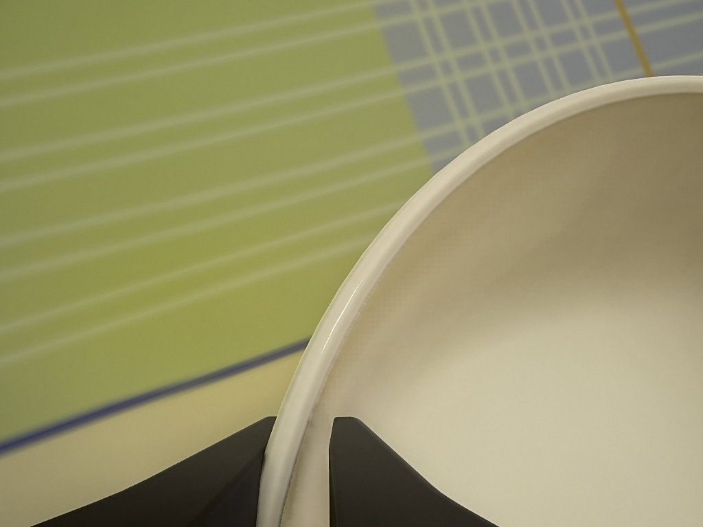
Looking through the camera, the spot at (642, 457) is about 11.8 centimetres away.
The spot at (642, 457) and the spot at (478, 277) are 5.2 centimetres apart.
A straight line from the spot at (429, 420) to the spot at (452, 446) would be 0.7 centimetres long.
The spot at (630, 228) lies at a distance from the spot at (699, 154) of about 1.8 centimetres.
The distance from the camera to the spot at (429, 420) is 10.6 centimetres.
